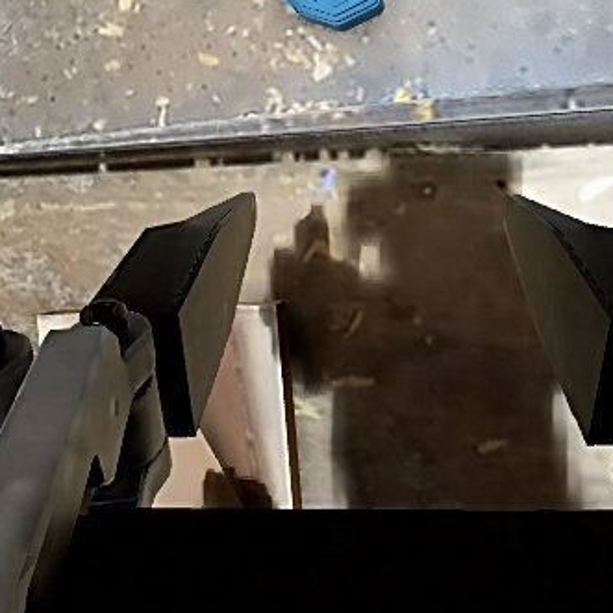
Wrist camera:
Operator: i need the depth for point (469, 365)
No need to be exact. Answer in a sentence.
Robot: I'd say 23 cm.
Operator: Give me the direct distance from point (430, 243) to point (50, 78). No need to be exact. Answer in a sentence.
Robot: I get 16 cm.
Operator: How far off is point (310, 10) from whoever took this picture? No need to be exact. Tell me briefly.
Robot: 19 cm, roughly.
